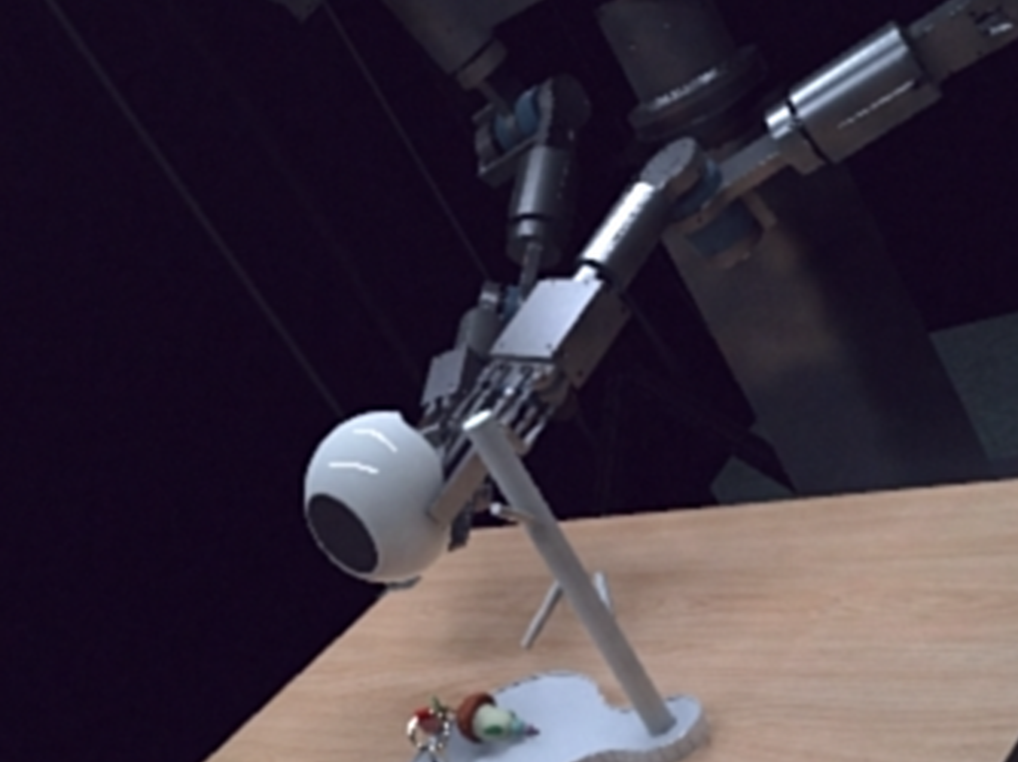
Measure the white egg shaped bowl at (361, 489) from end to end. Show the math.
Physical size ≈ 13.2 cm
Edges: (365, 414), (385, 581)
Size in the image = √((385 − 365)² + (581 − 414)²) = 168 px
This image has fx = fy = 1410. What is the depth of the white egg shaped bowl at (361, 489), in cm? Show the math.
Distance = focal length × physical size ÷ size in the image = 1410 × 13.2 ÷ 168 = 110.8 cm
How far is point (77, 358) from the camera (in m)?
2.30
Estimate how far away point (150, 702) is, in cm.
231.6
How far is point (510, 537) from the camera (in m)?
1.43
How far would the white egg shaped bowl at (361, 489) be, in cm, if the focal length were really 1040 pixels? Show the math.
Distance = focal length × physical size ÷ size in the image = 1040 × 13.2 ÷ 168 = 81.7 cm
